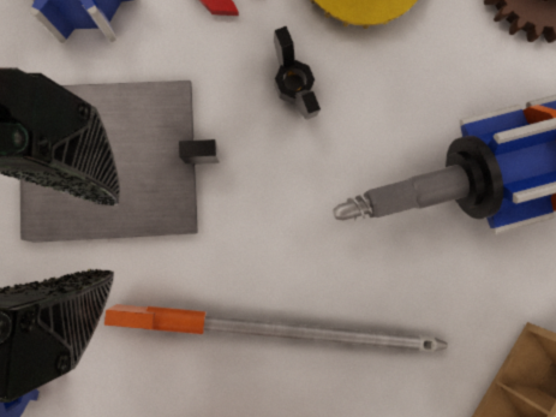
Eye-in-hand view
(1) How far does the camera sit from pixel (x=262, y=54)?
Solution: 0.293 meters
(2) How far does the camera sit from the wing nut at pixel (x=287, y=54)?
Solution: 0.271 meters
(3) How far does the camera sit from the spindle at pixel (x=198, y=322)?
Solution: 0.261 meters
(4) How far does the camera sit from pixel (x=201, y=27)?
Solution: 0.292 meters
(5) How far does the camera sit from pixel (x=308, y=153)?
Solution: 0.290 meters
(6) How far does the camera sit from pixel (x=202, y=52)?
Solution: 0.291 meters
